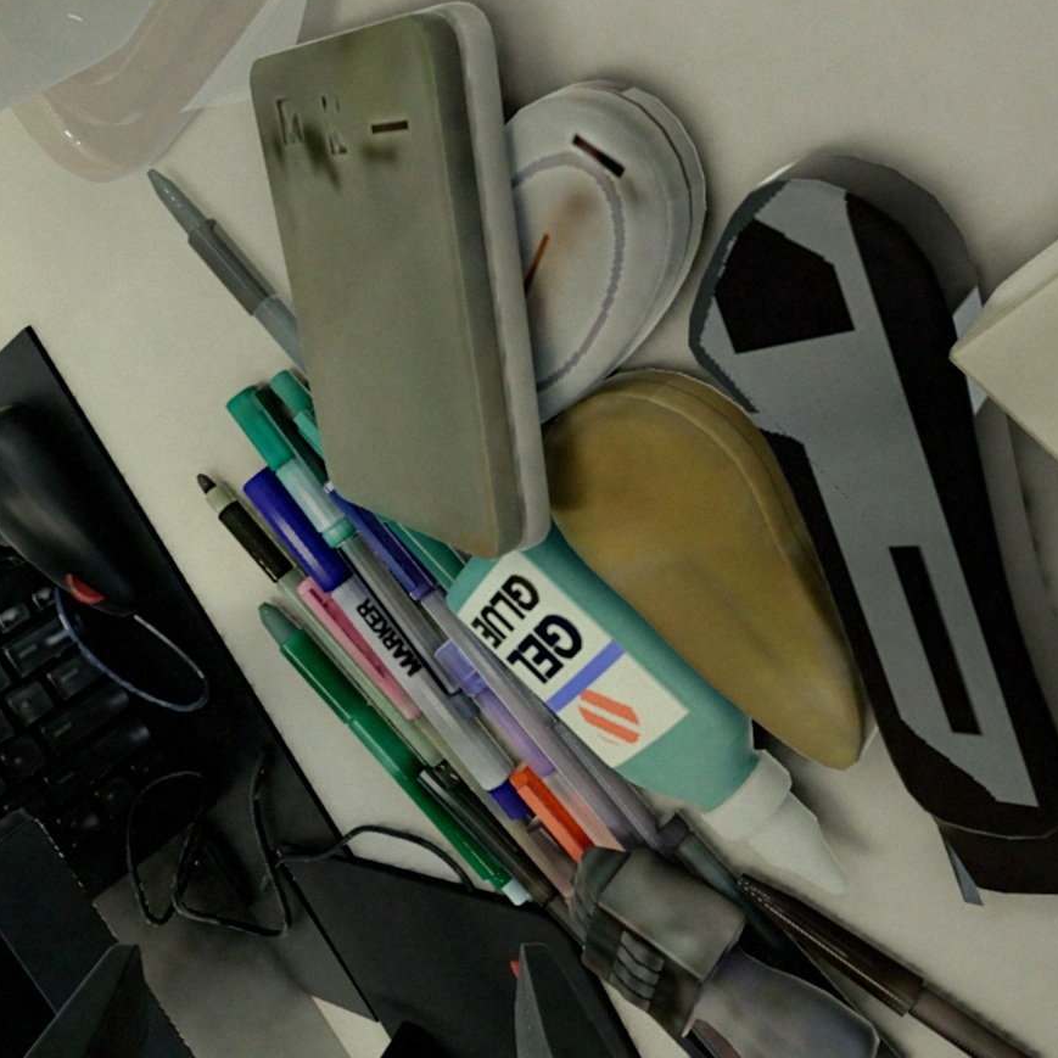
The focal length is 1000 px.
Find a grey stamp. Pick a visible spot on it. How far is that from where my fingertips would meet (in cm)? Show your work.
Where the fingertips would meet: pixel (331, 974), depth ~ 12.4 cm
Grey stamp: pixel (670, 934), depth ~ 24.6 cm
Ahead = object depth - fingertip depth = 24.6 - 12.4 = 12.2 cm
Right of the fingertips ~ 7.7 cm
Down from the fingertips ~ 5.1 cm
Total distance = sqrt(ahead**2 + right**2 + down**2) = sqrt(12.2**2 + 7.7**2 + 5.1**2) = 15.3 cm
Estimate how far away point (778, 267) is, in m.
0.154
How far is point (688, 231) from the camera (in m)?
0.172
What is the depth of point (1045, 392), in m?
0.131
